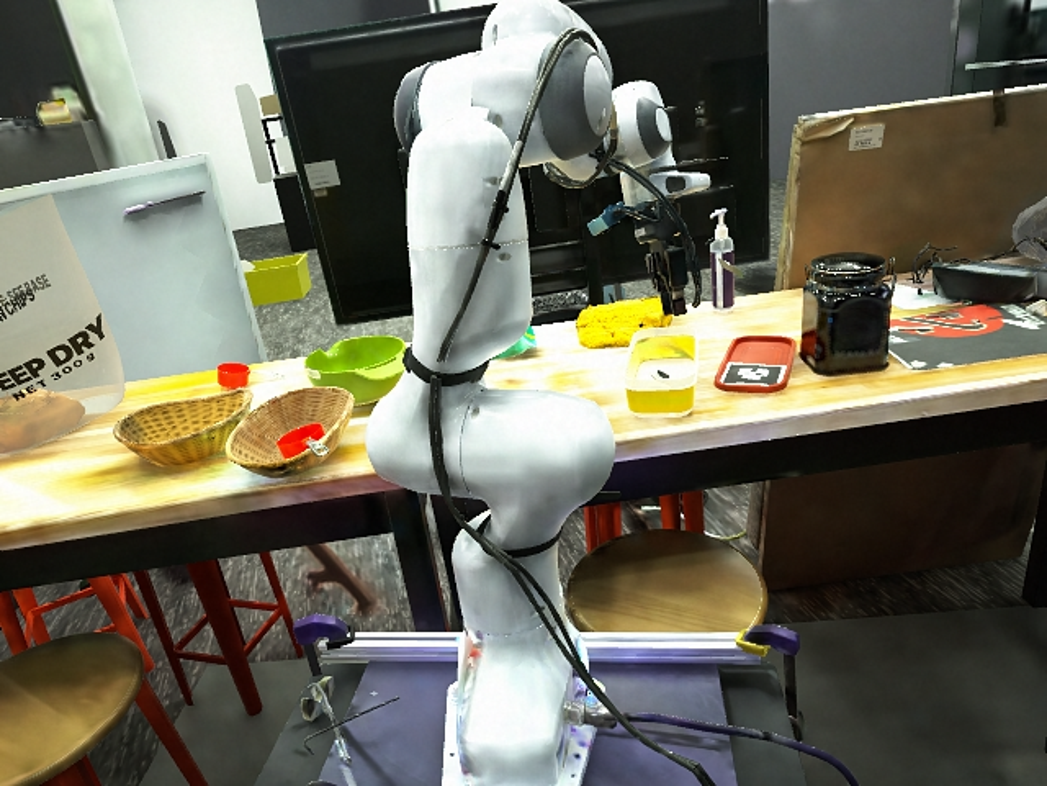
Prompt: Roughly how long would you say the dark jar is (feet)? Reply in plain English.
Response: The true length of the dark jar, not its pixel size, is 0.6 ft.

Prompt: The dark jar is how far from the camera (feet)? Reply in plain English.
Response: The camera sees the dark jar at a depth of 3.7 ft.

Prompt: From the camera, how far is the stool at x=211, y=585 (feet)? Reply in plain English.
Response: The range from the camera to the stool at x=211, y=585 is 5.8 ft.

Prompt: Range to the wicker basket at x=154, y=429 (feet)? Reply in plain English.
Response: The camera depth at the wicker basket at x=154, y=429 is 4.0 ft.

